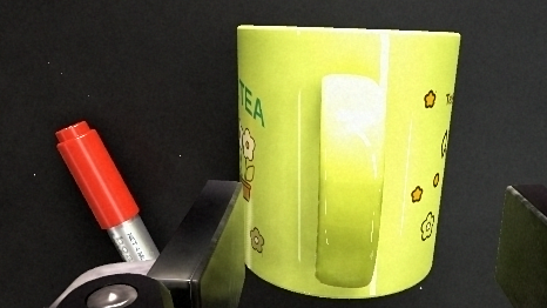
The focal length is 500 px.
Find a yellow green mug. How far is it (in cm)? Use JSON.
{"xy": [359, 138], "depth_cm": 12.9}
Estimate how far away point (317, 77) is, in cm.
15.9
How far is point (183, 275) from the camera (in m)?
0.06
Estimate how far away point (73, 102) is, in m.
0.23
